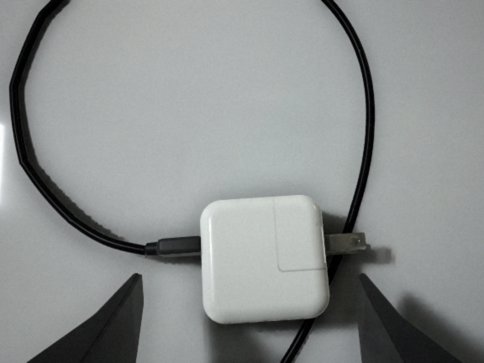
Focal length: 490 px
Between the black charger cable seen at (47,191) and the white charger seen at (246,263), the closer to the fingers is the white charger.
With respect to the gripper tips, the lateral displacement of the spot at pixel (70,91) is 0.080 m to the left.
Along where the gripper points, the separation between its tips and the spot at pixel (156,108) is 0.061 m.
The vertical component of the spot at pixel (156,108)'s offset from the gripper axis, in the wrist image, is 0.055 m up.
